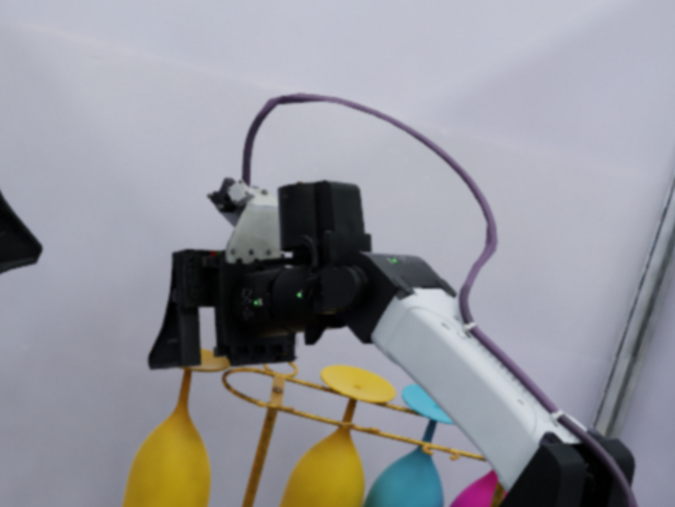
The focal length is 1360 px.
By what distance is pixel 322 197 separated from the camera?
3.656ft

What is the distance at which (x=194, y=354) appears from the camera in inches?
46.29

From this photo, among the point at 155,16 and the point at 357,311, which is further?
the point at 155,16

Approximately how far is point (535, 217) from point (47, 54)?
59.4cm

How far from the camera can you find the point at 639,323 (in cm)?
165.0

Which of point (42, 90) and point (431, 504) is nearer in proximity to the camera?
point (431, 504)

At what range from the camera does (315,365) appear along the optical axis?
5.266 feet

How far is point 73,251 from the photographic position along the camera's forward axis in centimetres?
150.4

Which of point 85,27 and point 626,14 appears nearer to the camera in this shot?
point 85,27

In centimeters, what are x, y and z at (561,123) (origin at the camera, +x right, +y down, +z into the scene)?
(26.0, -15.1, 159.4)

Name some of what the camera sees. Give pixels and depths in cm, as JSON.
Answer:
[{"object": "yellow wine glass", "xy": [183, 469], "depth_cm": 124.7}]

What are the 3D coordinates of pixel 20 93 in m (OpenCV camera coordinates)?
(-0.339, -0.170, 1.448)

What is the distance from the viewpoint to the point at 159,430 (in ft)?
4.141

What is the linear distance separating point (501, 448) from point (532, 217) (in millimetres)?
683

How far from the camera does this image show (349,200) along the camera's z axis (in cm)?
112.2

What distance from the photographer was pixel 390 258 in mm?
1074

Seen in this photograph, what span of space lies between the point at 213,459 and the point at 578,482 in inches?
29.72

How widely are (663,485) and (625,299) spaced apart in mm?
235
